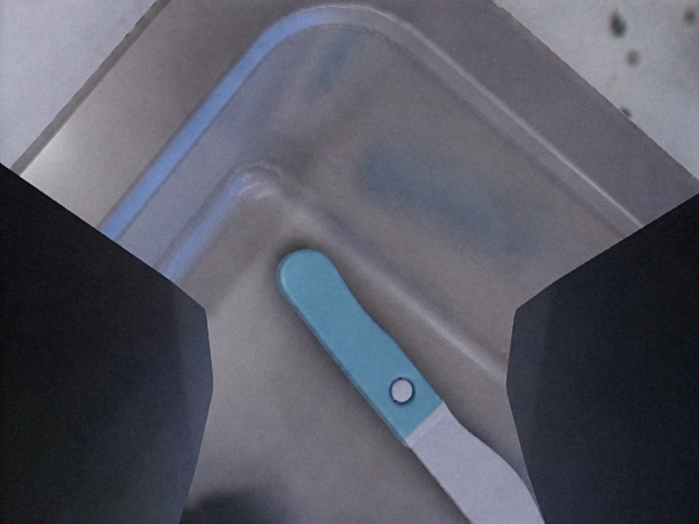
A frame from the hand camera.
**Question:** Quick one: depth of the blue handled knife at pixel (328,304) in mm?
**Answer:** ~193 mm

**Question:** Which of pixel (417,475) or pixel (434,70) is the shorter distance from the camera?
**Answer:** Pixel (434,70)

**Question:** Can you estimate how far the blue handled knife at pixel (328,304) is from pixel (411,283) in mm?
**Answer:** ~23 mm

**Question:** Find the distance between pixel (403,373) and the camera. (Unit: mm)
**Answer:** ~197 mm

**Question:** Give me the range from the camera to pixel (411,283). (Unit: mm)
**Answer:** ~203 mm

**Question:** What is the distance between the camera and pixel (308,359) in mm?
**Answer:** ~198 mm

